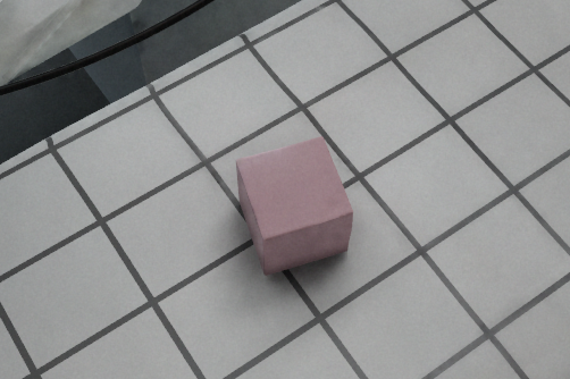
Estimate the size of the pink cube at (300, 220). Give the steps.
True span ≈ 4.5 cm
Opposite edges: (278, 148), (312, 260)
Span in pixels = sqrt((312 - 278)^2 + (260 - 148)^2) = 117 px
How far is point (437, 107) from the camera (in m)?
0.36
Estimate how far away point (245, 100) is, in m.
0.36
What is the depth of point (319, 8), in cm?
38.3
